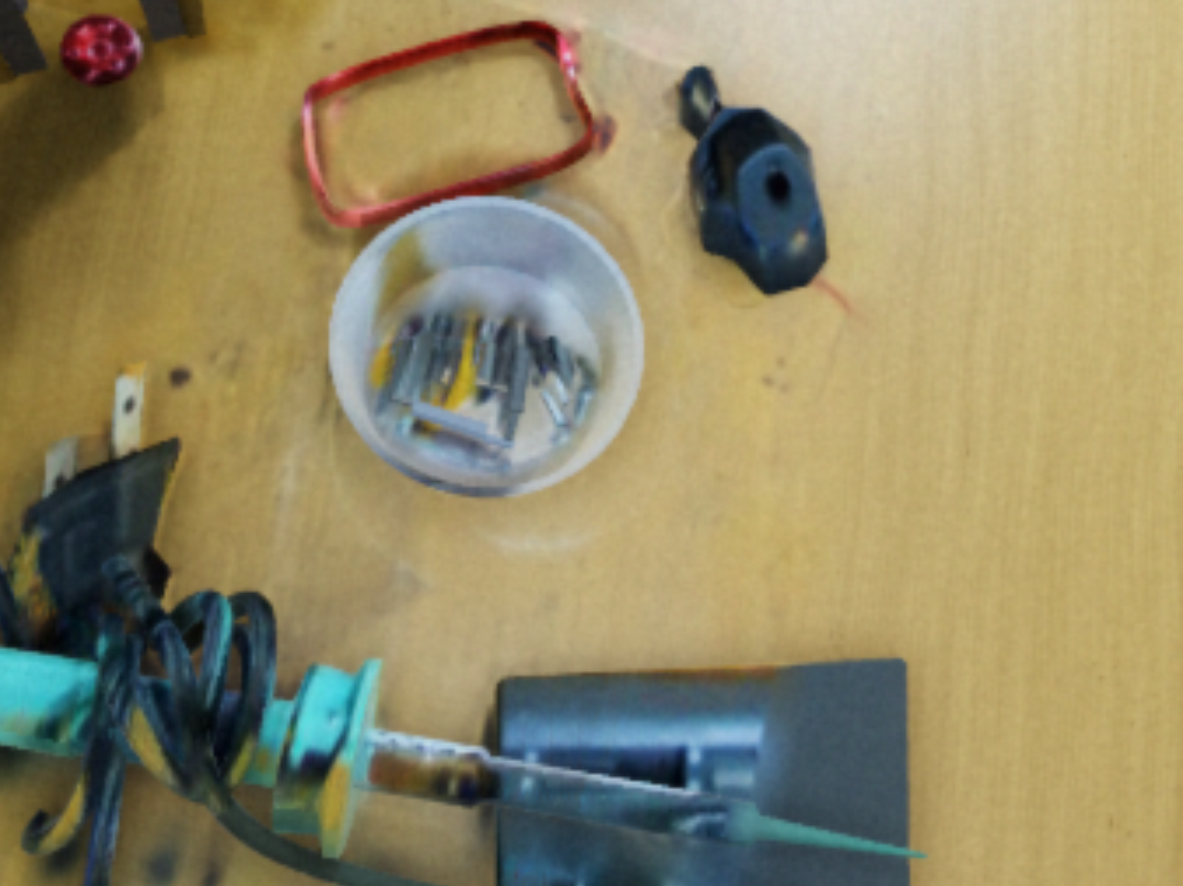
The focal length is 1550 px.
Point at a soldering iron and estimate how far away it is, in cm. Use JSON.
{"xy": [173, 653], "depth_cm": 30.8}
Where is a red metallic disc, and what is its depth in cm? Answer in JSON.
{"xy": [82, 47], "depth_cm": 37.1}
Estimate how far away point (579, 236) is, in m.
0.351
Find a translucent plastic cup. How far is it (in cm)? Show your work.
Position in the image: (477, 292)
Edges: (376, 238), (594, 456)
Apparent size = sqrt((594 - 376)^2 + (456 - 238)^2) = 308 px
True size ≈ 6.8 cm
Distance from the camera = focal length * true size / apparent size = 1550 * 6.8 / 308 = 34.2 cm
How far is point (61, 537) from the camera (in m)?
0.331
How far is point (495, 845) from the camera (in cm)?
34.4
